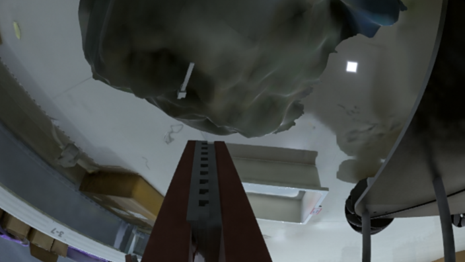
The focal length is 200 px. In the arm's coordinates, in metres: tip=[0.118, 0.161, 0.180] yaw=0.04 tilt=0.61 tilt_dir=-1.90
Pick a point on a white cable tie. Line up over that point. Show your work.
White cable tie: at (183, 90)
Going straight down, the gripper lands at: (243, 45)
Error right in the picture ≈ -0.041 m
Error up in the picture ≈ -0.037 m
Picture right, in the arm's axes = (cos(yaw), sin(yaw)) = (cos(0.04), sin(0.04)) = (0.999, 0.040)
Picture up, in the arm's axes = (-sin(yaw), cos(yaw)) = (-0.040, 0.999)
Move = error right * picture right + error up * picture up = -0.041 * (0.999, 0.040) + (-0.037) * (-0.040, 0.999) = (-0.039, -0.039) m
New position = tip + move = (0.118, 0.161) + (-0.039, -0.039) = (0.079, 0.122) m
Distance to move = sqrt((-0.039)^2 + (-0.039)^2) = 0.055 m
Lined up to begin with (within 0.02 m)? 0.055 >= 0.02, so no
